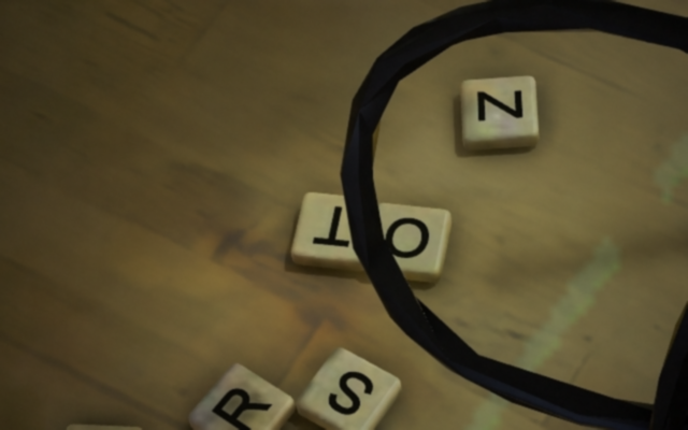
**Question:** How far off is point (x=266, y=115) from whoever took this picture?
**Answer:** 71.9 cm.

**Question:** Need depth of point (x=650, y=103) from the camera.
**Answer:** 70.8 cm.

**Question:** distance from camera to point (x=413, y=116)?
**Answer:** 71.4 cm.

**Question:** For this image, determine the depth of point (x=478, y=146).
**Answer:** 70.4 cm.

